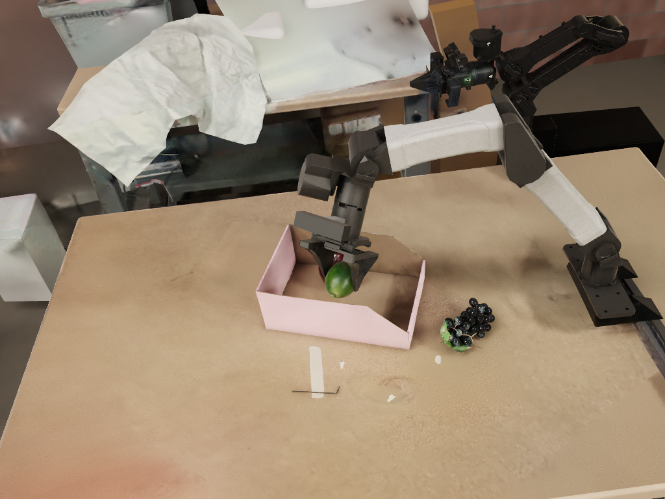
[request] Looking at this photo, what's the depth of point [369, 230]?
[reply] Approx. 1518 millimeters.
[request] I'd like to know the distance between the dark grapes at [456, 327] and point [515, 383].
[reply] Approx. 151 millimeters.
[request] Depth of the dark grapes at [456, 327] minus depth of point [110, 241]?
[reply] Approx. -357 millimeters.
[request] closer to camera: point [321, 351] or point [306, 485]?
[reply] Point [306, 485].
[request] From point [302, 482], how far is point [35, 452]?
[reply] Approx. 505 millimeters.
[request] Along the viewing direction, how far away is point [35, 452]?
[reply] Approx. 1141 millimeters.
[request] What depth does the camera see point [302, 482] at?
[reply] Approx. 1051 millimeters.
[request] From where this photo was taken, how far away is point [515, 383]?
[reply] Approx. 1158 millimeters.
